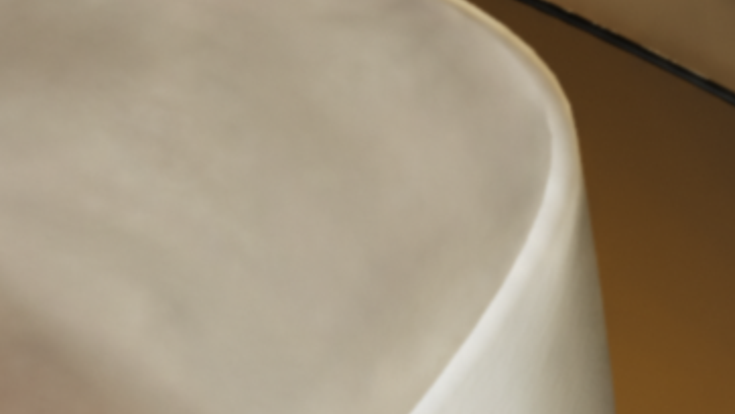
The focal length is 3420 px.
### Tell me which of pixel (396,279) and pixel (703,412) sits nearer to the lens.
Pixel (396,279) is nearer the lens.

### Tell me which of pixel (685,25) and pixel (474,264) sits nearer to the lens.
Pixel (474,264) is nearer the lens.

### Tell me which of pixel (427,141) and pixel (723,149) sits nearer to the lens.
Pixel (427,141) is nearer the lens.

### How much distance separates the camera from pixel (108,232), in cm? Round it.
Depth: 75 centimeters.

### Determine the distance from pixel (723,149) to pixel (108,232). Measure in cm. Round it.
Roughly 16 centimeters.

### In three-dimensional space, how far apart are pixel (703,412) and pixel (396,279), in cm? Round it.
The distance is about 37 centimeters.

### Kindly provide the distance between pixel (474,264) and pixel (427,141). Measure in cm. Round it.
It comes to 3 centimeters.

